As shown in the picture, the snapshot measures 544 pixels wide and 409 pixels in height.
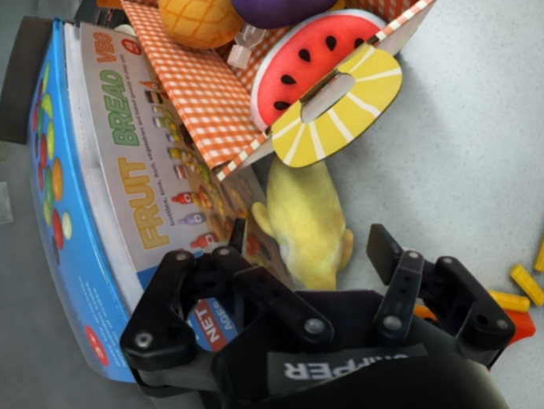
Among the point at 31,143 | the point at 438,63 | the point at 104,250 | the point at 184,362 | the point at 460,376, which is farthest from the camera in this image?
the point at 31,143

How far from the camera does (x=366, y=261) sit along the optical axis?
236 mm

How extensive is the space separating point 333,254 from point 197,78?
0.186 meters

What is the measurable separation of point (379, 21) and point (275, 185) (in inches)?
5.88

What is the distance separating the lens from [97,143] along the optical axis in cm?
14.4

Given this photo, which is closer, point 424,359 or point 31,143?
point 424,359

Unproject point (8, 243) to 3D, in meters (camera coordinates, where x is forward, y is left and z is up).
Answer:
(0.251, 0.355, -0.053)

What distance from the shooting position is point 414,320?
0.084m

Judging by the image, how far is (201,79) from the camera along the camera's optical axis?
22.4 centimetres

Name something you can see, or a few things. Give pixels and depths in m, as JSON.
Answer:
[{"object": "toy fry", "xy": [537, 296], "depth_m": 0.149}, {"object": "yellow banana plushie", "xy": [310, 261], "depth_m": 0.197}]

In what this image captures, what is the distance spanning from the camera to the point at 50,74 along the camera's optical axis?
0.493ft

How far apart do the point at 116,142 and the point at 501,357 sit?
0.372 metres

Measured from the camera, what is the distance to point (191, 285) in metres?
0.112

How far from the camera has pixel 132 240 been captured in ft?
0.465

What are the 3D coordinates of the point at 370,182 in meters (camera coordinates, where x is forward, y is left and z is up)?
(0.227, -0.084, 0.019)

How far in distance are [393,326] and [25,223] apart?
444mm

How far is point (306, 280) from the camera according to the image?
207mm

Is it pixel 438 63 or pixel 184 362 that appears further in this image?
pixel 438 63
